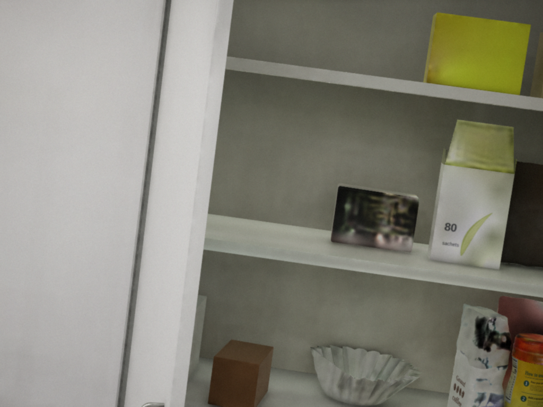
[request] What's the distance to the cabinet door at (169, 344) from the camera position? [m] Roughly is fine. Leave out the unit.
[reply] 1.4
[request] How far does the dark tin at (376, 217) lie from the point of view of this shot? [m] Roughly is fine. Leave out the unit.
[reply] 1.8
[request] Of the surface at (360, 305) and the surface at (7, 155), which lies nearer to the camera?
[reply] surface at (7, 155)
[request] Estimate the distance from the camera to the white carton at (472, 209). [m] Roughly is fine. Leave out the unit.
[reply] 1.8
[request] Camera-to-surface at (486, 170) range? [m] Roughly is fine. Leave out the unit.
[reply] 1.8
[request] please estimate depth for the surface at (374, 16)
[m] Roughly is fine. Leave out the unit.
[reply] 1.9
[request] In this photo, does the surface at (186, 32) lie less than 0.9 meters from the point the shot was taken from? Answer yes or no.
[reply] No
